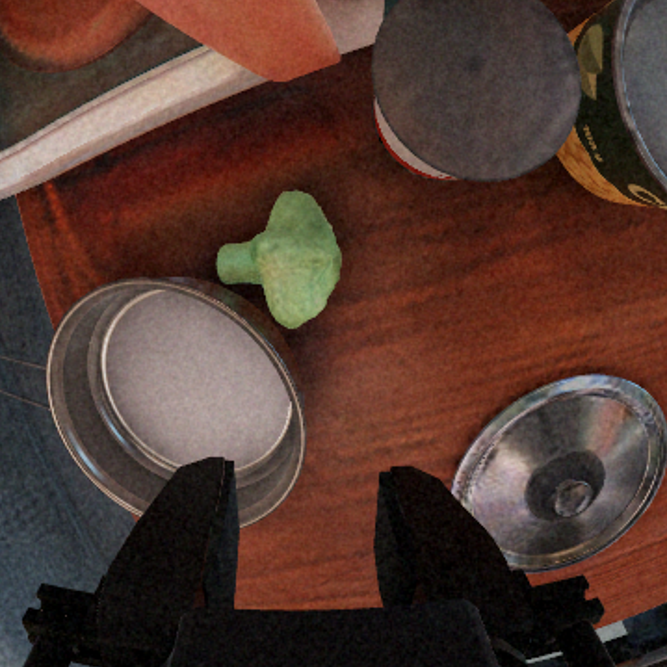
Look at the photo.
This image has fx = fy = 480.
Prompt: Tell me the distance between the spot at pixel (x=521, y=123) and the silver pot lid located at (x=578, y=457).
Response: Approx. 14 centimetres.

Prompt: What's farther from the viewpoint: the silver pot lid located at (x=578, y=457) or the green broccoli located at (x=290, y=248)?
Response: The silver pot lid.

Prompt: The spot at pixel (x=627, y=402) vs the spot at pixel (x=521, y=123), which is nearer the lens?
Response: The spot at pixel (x=521, y=123).

